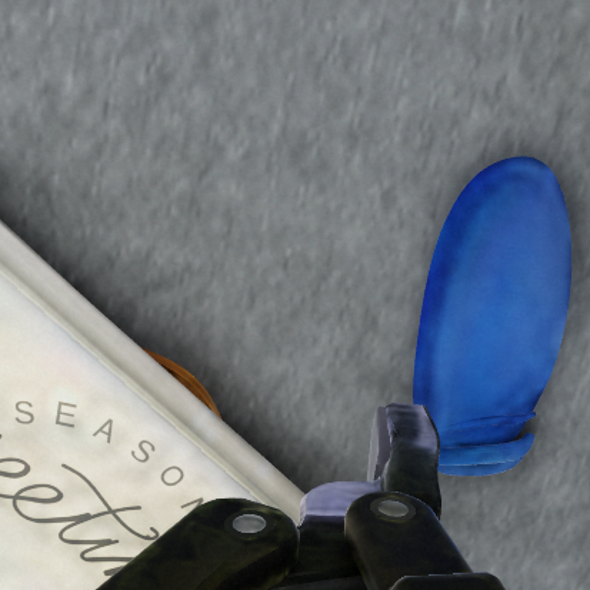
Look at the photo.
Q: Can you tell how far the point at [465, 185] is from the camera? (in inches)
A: 7.5 in
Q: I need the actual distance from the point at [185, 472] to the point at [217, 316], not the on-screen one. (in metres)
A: 0.034 m
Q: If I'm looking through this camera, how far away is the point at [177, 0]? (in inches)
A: 7.3 in
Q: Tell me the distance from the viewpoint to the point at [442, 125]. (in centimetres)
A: 18.9 cm
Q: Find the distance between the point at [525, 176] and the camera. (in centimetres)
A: 18.7 cm
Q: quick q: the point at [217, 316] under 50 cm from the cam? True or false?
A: true
